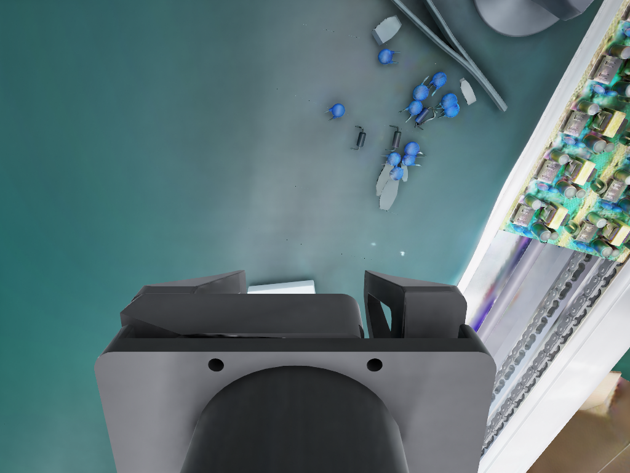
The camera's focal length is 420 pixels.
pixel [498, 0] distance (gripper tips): 165 millimetres
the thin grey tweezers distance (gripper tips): 141 millimetres
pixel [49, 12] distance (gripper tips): 185 millimetres
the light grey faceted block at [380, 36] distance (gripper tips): 129 millimetres
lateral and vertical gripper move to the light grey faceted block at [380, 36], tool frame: 38 millimetres right and 115 millimetres up
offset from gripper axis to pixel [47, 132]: 146 millimetres left and 67 millimetres up
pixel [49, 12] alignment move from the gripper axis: 127 millimetres left and 126 millimetres up
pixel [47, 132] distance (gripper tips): 170 millimetres
